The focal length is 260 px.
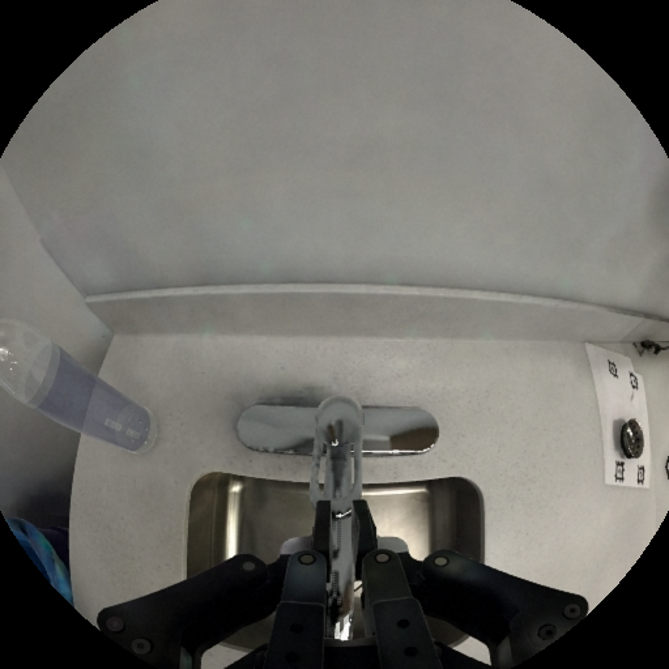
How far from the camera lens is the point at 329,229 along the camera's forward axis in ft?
0.780

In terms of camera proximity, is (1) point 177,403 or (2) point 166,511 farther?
(1) point 177,403

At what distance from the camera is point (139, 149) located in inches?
5.69

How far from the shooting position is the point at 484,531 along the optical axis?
224 millimetres

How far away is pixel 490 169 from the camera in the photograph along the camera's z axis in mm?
166

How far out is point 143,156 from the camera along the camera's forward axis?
15.1cm

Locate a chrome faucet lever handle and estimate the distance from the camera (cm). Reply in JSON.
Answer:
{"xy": [336, 427], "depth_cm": 20.9}

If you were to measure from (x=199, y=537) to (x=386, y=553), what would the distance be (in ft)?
1.237

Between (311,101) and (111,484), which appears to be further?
(111,484)

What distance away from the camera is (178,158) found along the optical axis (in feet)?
0.533

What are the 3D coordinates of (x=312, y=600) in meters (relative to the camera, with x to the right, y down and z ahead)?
(-0.006, 0.071, 0.043)

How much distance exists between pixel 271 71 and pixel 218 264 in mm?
213

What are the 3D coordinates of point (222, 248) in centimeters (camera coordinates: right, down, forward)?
(-12.2, -9.3, 25.6)

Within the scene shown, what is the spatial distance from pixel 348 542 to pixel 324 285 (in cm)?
26.0

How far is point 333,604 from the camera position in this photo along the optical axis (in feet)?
0.339

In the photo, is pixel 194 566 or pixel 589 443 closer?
pixel 194 566

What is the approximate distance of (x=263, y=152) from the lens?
0.169 m

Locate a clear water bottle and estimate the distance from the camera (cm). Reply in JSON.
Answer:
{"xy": [82, 401], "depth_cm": 16.6}

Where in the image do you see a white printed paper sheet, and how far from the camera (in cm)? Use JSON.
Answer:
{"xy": [621, 399], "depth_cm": 29.0}

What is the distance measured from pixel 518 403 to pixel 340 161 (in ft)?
1.277

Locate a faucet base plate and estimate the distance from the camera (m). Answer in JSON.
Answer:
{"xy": [284, 431], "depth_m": 0.290}
